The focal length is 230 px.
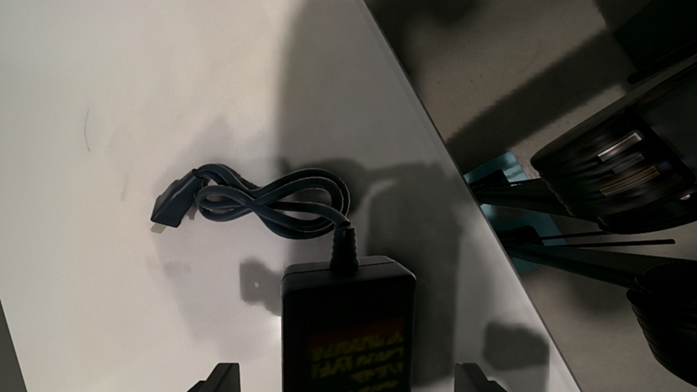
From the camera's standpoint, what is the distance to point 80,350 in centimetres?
28.1

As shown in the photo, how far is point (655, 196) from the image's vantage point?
0.725 feet

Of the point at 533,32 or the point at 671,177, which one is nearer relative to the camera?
the point at 671,177

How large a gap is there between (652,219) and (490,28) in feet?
2.389

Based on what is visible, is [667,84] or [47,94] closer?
[667,84]

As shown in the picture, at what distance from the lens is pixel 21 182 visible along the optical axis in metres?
0.313

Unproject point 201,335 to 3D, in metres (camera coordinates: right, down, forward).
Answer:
(-0.114, 0.109, 0.178)

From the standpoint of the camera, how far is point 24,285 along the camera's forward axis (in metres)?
0.350

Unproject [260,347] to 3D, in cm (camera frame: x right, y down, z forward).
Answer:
(-5.9, 10.1, 15.3)

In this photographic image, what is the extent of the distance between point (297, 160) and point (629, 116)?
0.329 metres

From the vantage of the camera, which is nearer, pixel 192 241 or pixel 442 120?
pixel 192 241

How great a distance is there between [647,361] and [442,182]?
1052 mm

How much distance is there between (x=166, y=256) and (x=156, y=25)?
176 millimetres

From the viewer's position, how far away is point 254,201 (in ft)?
0.387

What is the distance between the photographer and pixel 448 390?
0.105 metres

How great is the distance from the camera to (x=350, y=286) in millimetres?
80

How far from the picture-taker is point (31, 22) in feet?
0.830
